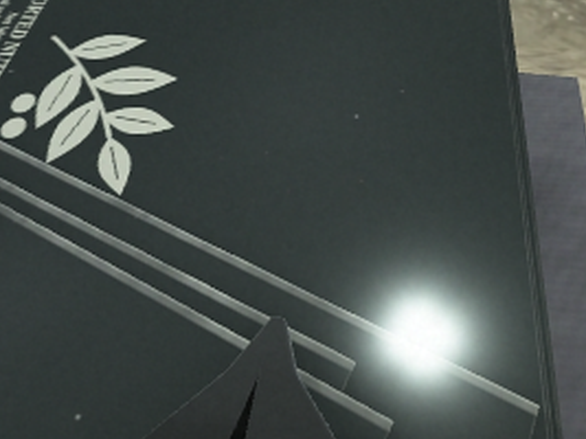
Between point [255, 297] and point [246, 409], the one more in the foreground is point [246, 409].
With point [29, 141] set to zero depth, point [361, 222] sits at -3 cm.
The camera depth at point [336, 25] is 21 cm.
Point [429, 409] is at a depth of 12 cm.
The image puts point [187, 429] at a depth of 6 cm.
